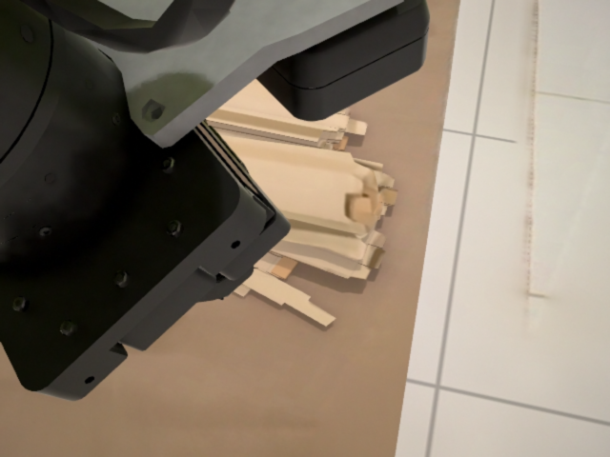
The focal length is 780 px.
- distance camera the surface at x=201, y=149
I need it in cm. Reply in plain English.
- It's about 17.5 centimetres away.
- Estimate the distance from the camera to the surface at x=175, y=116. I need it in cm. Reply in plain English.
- Close to 16.9 centimetres.
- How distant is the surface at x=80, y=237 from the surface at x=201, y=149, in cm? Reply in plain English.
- Somewhere around 3.4 centimetres.
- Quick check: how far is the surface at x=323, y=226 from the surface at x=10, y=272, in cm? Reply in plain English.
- 39.9 centimetres
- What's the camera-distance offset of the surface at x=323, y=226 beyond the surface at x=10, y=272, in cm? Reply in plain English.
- 39.0 centimetres farther.
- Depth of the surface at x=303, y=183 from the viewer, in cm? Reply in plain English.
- Roughly 60.9 centimetres from the viewpoint.
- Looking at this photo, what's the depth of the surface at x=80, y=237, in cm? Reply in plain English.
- Roughly 17.7 centimetres.
